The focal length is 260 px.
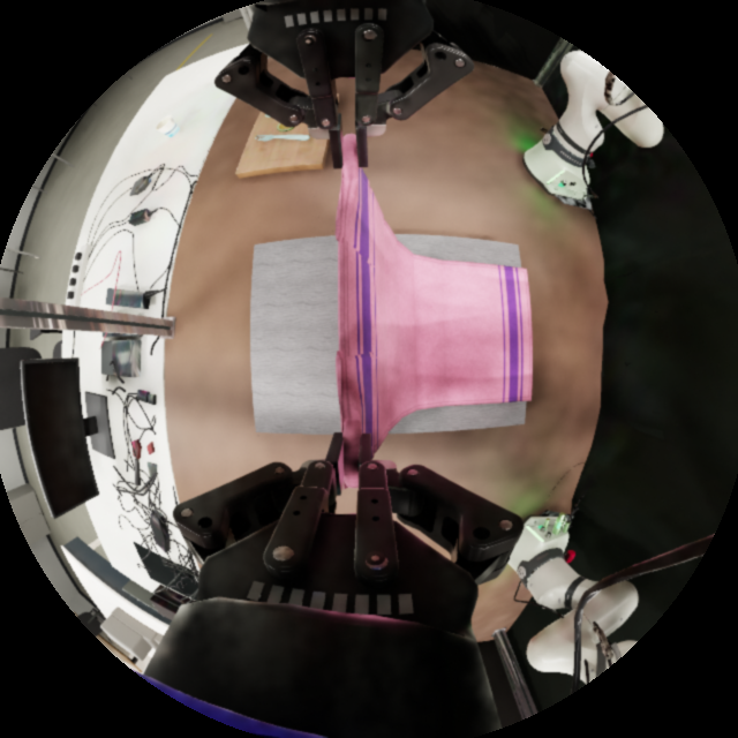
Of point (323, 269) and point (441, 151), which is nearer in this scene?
point (323, 269)

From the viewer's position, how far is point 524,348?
44.0cm

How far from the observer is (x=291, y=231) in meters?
0.523

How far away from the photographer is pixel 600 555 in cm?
38.1

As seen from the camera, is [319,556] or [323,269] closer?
[319,556]

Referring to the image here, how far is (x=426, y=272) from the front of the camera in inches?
16.57

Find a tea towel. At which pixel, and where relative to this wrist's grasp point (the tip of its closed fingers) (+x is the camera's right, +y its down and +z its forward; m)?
[413,305], offset (0.080, -0.150, 0.246)

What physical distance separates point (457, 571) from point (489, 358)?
437mm

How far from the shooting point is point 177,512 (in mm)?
70

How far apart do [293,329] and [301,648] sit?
45.7cm

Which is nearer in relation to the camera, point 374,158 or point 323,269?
point 323,269

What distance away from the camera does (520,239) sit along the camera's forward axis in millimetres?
517

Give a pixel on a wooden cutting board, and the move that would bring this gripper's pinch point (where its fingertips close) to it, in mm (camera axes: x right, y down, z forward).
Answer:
(292, 157), offset (-179, -571, 326)

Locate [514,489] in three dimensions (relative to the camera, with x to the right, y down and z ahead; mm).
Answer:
(370, 306, 552)

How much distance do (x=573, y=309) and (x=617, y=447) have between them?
38.1cm

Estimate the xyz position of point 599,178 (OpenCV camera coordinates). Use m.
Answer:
(0.701, -0.582, 0.429)

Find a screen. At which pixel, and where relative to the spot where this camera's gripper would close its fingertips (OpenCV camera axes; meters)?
(100, 439), offset (-0.920, 0.197, 0.393)

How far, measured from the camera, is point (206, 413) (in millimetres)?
548

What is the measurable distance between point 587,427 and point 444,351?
520 millimetres

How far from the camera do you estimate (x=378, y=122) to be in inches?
4.26
